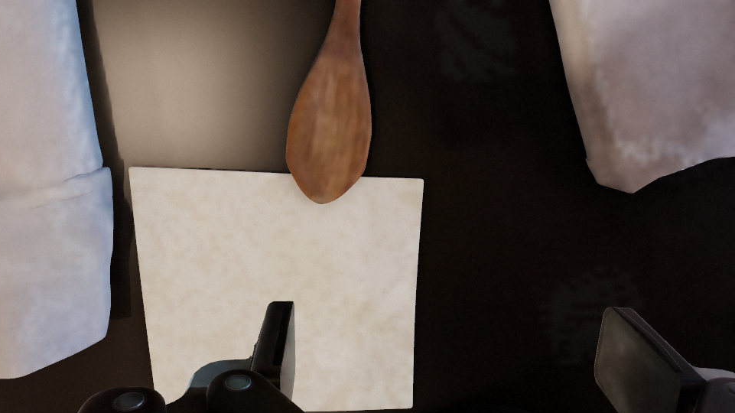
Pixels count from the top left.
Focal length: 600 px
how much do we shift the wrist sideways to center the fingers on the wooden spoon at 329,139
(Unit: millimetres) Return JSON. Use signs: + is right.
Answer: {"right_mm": -35}
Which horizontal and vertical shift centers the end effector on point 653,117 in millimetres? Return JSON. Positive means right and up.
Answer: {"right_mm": 134, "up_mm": 35}
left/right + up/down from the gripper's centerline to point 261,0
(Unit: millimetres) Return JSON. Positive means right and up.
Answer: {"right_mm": -70, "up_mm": 94}
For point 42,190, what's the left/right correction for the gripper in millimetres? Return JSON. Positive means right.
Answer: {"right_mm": -182}
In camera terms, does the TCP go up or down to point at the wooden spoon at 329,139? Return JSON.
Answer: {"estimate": "up"}
